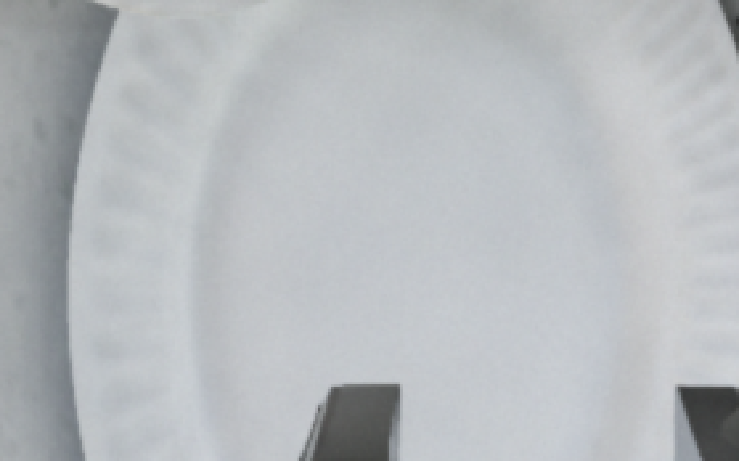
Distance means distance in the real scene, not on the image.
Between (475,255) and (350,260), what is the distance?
4.1cm

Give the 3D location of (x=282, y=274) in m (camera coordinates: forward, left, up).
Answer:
(0.407, 0.018, -0.009)

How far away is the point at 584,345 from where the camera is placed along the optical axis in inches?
18.92

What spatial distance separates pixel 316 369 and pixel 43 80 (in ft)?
0.29

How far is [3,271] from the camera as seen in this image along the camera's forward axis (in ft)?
1.18

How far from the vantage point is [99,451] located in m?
0.35

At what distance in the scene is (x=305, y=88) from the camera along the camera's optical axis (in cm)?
41.3

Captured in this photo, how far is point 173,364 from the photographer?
1.234 feet

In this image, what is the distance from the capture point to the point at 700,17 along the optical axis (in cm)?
49.2

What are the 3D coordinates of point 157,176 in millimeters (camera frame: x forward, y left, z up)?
(369, 39, 10)

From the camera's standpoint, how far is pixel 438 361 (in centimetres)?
44.2

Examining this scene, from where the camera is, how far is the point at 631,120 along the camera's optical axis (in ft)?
1.60

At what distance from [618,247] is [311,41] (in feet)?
0.38

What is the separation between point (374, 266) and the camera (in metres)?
0.43

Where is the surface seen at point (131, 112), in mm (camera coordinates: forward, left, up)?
(361, 42, 21)
